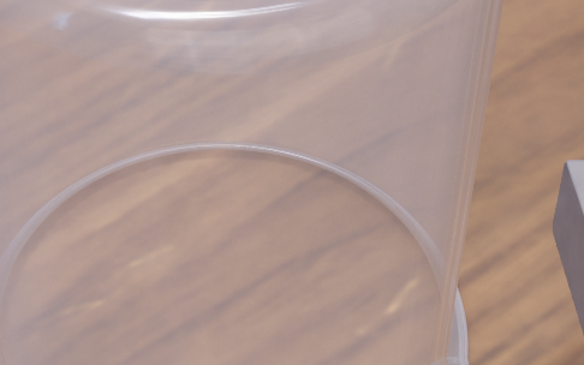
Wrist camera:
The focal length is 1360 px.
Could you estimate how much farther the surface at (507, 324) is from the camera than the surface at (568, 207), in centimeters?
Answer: Approx. 6.6 centimetres.
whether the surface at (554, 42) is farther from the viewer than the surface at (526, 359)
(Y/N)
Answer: Y.
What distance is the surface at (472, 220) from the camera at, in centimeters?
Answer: Approx. 23.7 centimetres.
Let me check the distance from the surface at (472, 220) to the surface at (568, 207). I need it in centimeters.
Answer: Approx. 8.1 centimetres.
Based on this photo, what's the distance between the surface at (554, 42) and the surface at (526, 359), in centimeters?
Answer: Approx. 7.5 centimetres.
